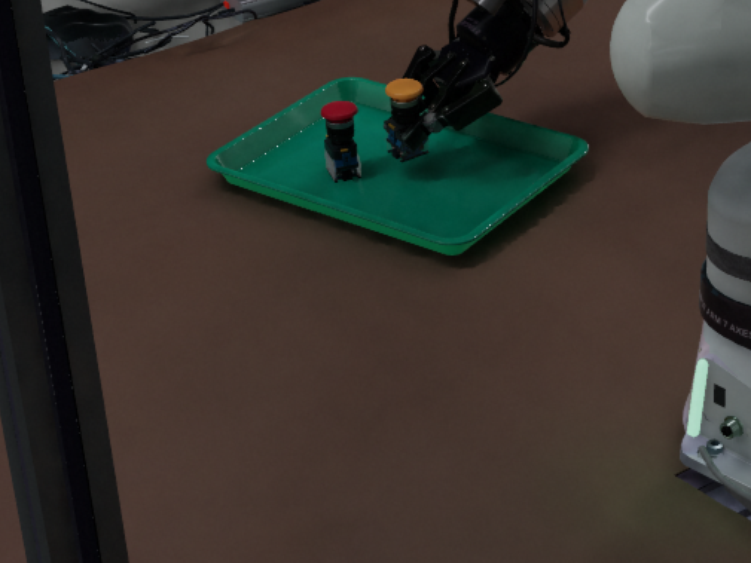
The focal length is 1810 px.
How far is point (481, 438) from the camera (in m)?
1.483
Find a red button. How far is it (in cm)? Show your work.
Position in the image: (342, 140)
Opposite edges: (339, 101), (343, 181)
Size in the image = √((343 − 339)² + (181 − 101)²) = 80 px
Real size ≈ 8.6 cm
Distance = focal length × real size ÷ size in the image = 1810 × 8.6 ÷ 80 = 194.6 cm
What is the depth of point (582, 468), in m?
1.441
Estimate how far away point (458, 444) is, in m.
1.478
